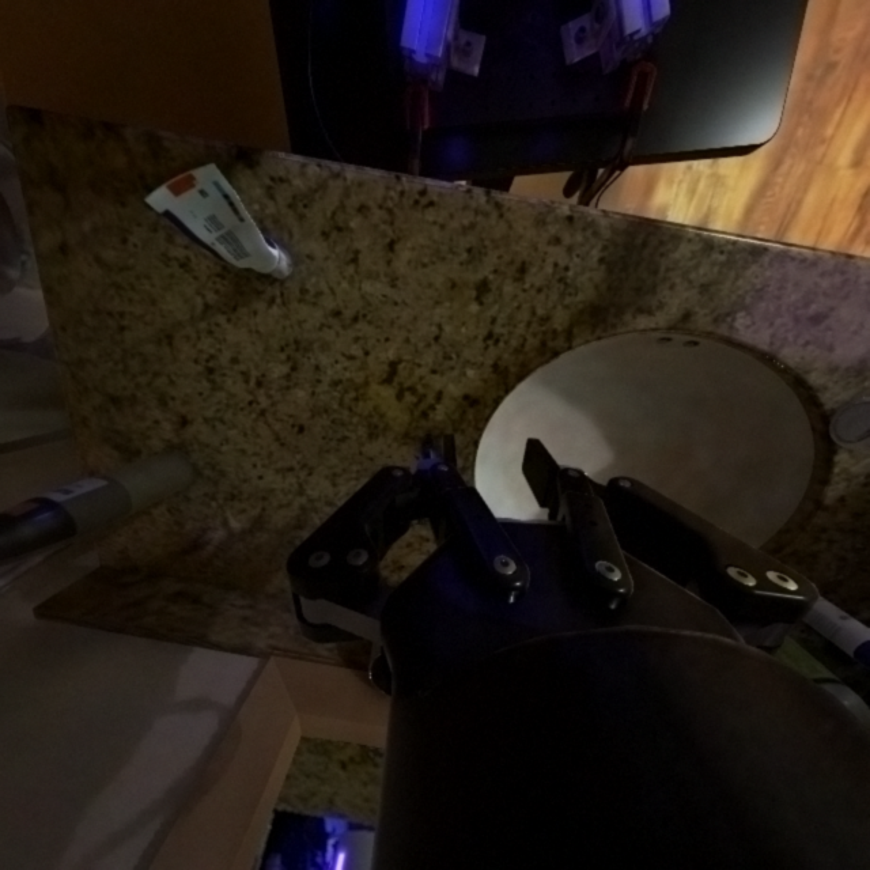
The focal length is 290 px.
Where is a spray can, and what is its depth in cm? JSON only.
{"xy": [90, 509], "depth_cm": 27.6}
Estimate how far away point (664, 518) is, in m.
0.101
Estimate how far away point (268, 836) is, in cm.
24.6
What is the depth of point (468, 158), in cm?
37.2
